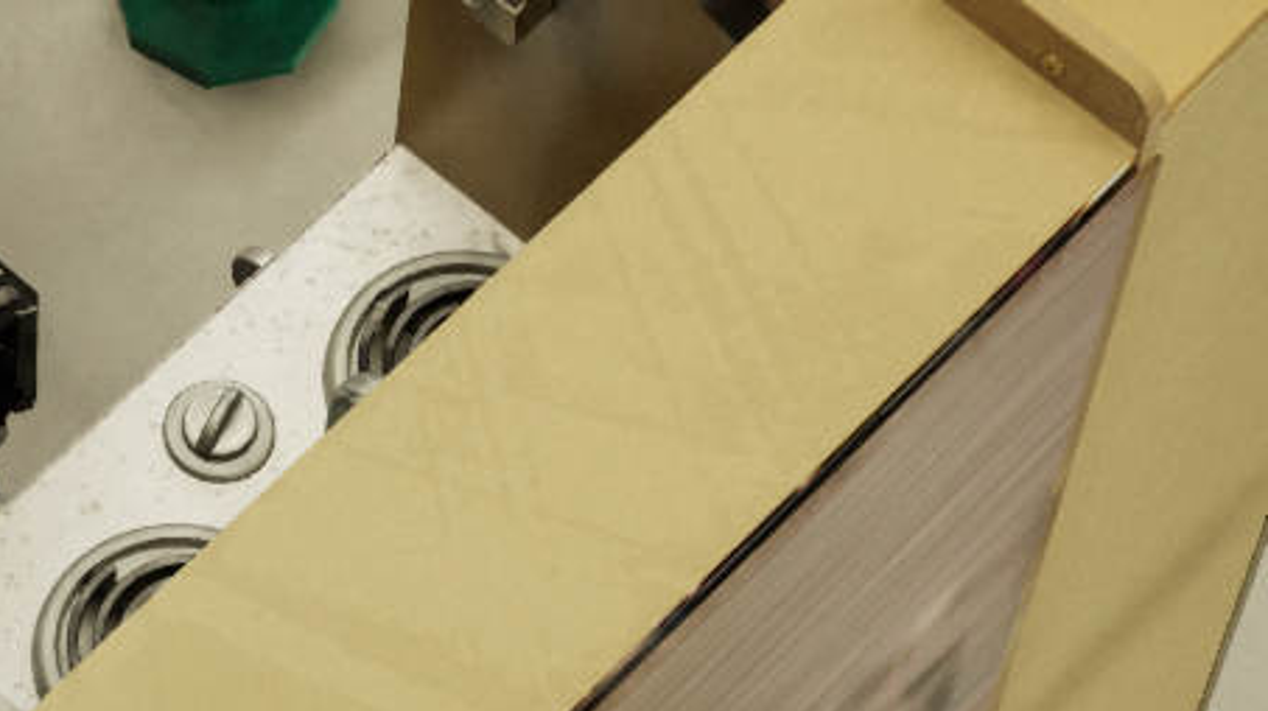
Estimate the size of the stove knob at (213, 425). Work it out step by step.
True size ≈ 3.6 cm
Edges: (181, 425), (257, 425)
Apparent size = 257 - 181 = 76 px
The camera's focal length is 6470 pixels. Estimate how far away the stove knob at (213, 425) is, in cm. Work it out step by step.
Depth = focal length · true size / apparent size = 6470 · 3.6 / 76 = 306.5 cm
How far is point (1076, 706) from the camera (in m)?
3.296
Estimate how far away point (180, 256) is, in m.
3.769
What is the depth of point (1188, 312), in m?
2.921
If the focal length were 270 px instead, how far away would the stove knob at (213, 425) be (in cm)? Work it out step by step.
Depth = focal length · true size / apparent size = 270 · 3.6 / 76 = 12.8 cm
